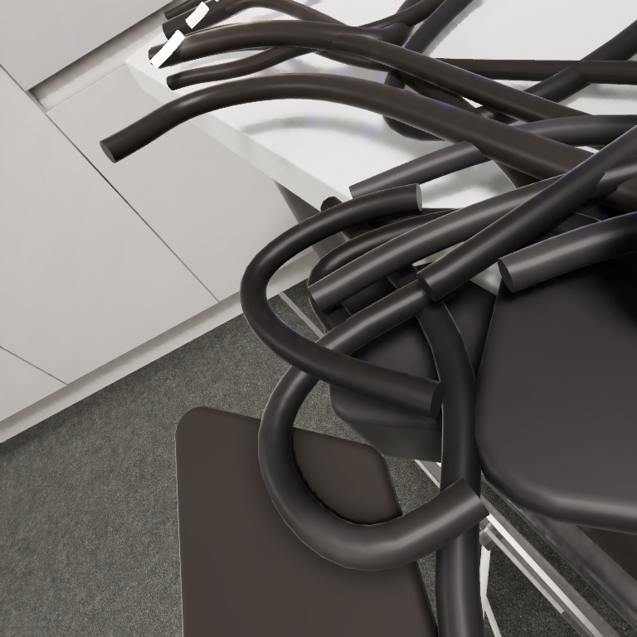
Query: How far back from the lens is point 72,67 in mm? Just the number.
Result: 695
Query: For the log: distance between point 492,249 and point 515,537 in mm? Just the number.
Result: 327
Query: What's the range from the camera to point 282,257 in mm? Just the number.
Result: 120
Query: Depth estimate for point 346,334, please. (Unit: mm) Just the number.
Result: 101
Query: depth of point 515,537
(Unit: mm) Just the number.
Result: 338
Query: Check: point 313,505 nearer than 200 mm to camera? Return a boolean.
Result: True
